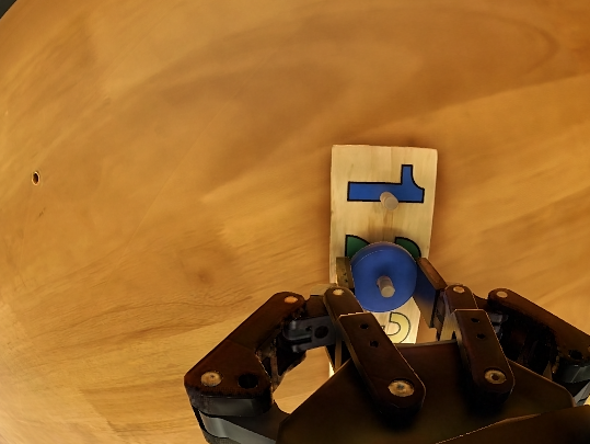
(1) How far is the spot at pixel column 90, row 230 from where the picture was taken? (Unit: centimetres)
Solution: 18.6 centimetres
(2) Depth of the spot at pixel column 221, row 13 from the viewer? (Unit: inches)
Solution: 5.7 inches
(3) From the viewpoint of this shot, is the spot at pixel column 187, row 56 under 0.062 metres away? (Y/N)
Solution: N
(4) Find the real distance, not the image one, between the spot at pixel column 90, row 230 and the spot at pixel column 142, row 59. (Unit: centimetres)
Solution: 11.4 centimetres
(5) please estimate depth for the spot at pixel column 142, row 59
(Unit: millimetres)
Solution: 154 millimetres
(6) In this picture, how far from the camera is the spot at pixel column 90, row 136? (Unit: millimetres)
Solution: 169 millimetres
